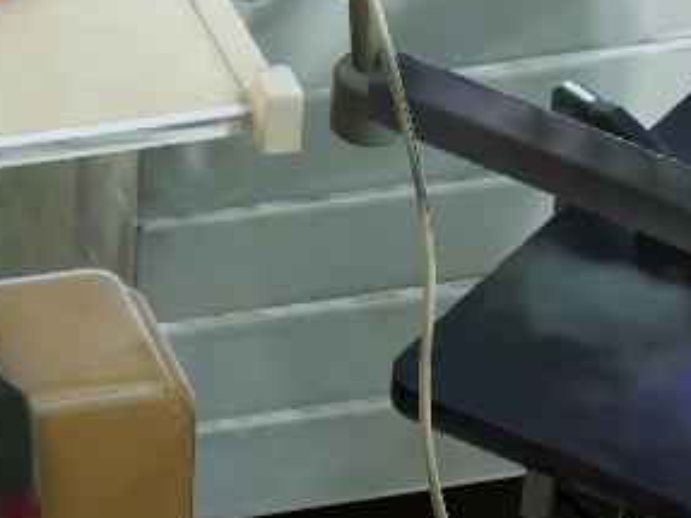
Input: How far off is pixel column 381, row 422 from whoever took this picture? (in feet)
Output: about 12.6ft
Input: Can you tell how far pixel column 581, row 162 is from the camera? (in feet)
Output: about 8.1ft
Input: How far into the scene is pixel column 408, row 266, counting from the camera? (in feet)
Output: about 12.4ft
Input: How far from the camera would you say pixel column 87, row 215 is? (in feet)
Output: about 12.5ft
Input: Pixel column 244, row 478 further away than pixel column 451, row 345? Yes or no?
Output: yes
Input: In this picture, how far from the camera is pixel column 533, row 254? (in feet)
Output: about 10.1ft
